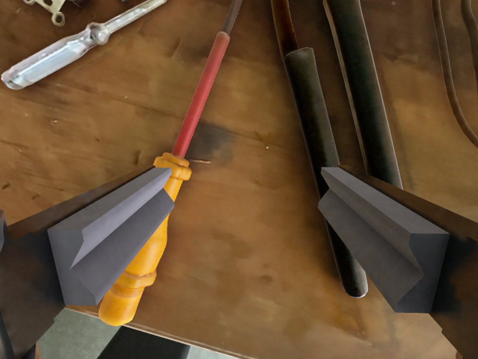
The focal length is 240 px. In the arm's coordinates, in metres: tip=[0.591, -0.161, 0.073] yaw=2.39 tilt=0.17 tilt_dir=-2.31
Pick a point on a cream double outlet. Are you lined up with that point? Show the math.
Cream double outlet: at (52, 7)
Going straight down, the gripper lands at: (246, 174)
Error right in the picture: about -0.126 m
Error up in the picture: about 0.109 m
Picture right, in the arm's axes = (cos(yaw), sin(yaw)) = (cos(2.39), sin(2.39)) = (-0.731, 0.683)
Picture up, in the arm's axes = (-sin(yaw), cos(yaw)) = (-0.683, -0.731)
Move = error right * picture right + error up * picture up = -0.126 * (-0.731, 0.683) + 0.109 * (-0.683, -0.731) = (0.018, -0.166) m
Target = tip + move = (0.591, -0.161) + (0.018, -0.166) = (0.609, -0.327) m
Distance to move = sqrt(0.018^2 + (-0.166)^2) = 0.167 m
Lined up (within 0.02 m)? 0.167 >= 0.02, so no
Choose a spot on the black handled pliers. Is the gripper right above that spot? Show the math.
Black handled pliers: at (374, 156)
Going straight down, the gripper lands at: (246, 174)
Error right in the picture: about 0.081 m
Error up in the picture: about 0.013 m
Picture right, in the arm's axes = (cos(yaw), sin(yaw)) = (cos(2.39), sin(2.39)) = (-0.731, 0.683)
Picture up, in the arm's axes = (-sin(yaw), cos(yaw)) = (-0.683, -0.731)
Move = error right * picture right + error up * picture up = 0.081 * (-0.731, 0.683) + 0.013 * (-0.683, -0.731) = (-0.068, 0.046) m
Target = tip + move = (0.591, -0.161) + (-0.068, 0.046) = (0.523, -0.115) m
Distance to move = sqrt((-0.068)^2 + 0.046^2) = 0.082 m
Lined up (within 0.02 m)? 0.082 >= 0.02, so no
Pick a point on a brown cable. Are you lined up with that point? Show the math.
Brown cable: at (444, 68)
Going straight down, the gripper lands at: (246, 174)
Error right in the picture: about 0.124 m
Error up in the picture: about 0.068 m
Picture right, in the arm's axes = (cos(yaw), sin(yaw)) = (cos(2.39), sin(2.39)) = (-0.731, 0.683)
Picture up, in the arm's axes = (-sin(yaw), cos(yaw)) = (-0.683, -0.731)
Move = error right * picture right + error up * picture up = 0.124 * (-0.731, 0.683) + 0.068 * (-0.683, -0.731) = (-0.137, 0.035) m
Target = tip + move = (0.591, -0.161) + (-0.137, 0.035) = (0.454, -0.126) m
Distance to move = sqrt((-0.137)^2 + 0.035^2) = 0.141 m
Lined up (within 0.02 m)? 0.141 >= 0.02, so no
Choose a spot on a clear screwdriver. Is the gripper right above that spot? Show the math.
Clear screwdriver: at (63, 53)
Going straight down, the gripper lands at: (246, 174)
Error right in the picture: about -0.122 m
Error up in the picture: about 0.081 m
Picture right, in the arm's axes = (cos(yaw), sin(yaw)) = (cos(2.39), sin(2.39)) = (-0.731, 0.683)
Picture up, in the arm's axes = (-sin(yaw), cos(yaw)) = (-0.683, -0.731)
Move = error right * picture right + error up * picture up = -0.122 * (-0.731, 0.683) + 0.081 * (-0.683, -0.731) = (0.034, -0.143) m
Target = tip + move = (0.591, -0.161) + (0.034, -0.143) = (0.625, -0.304) m
Distance to move = sqrt(0.034^2 + (-0.143)^2) = 0.147 m
Lined up (within 0.02 m)? 0.147 >= 0.02, so no
